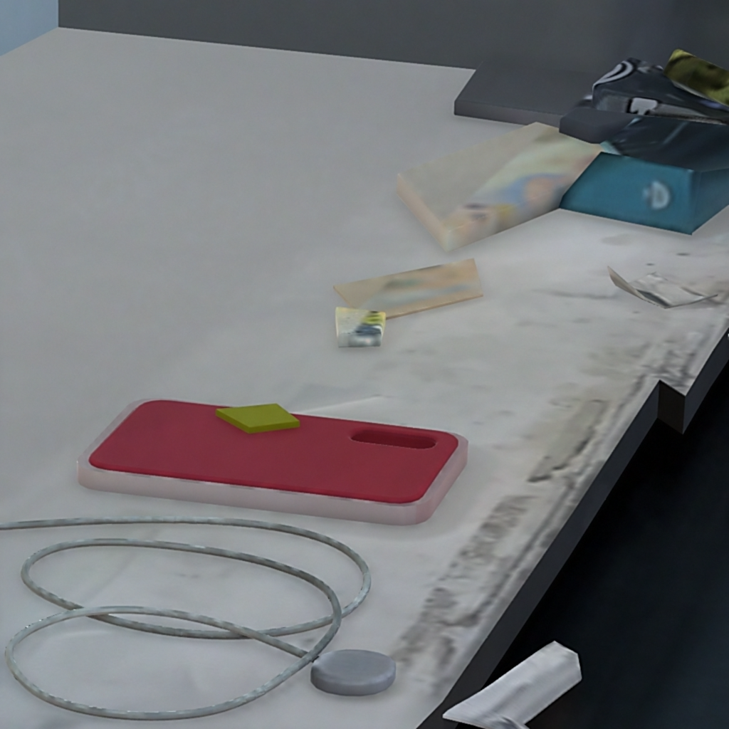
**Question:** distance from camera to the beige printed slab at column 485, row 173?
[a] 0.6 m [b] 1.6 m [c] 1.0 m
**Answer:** [b]

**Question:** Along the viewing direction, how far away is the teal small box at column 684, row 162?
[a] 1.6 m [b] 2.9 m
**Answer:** [a]

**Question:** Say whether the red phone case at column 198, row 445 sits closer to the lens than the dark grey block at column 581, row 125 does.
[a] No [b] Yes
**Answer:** [b]

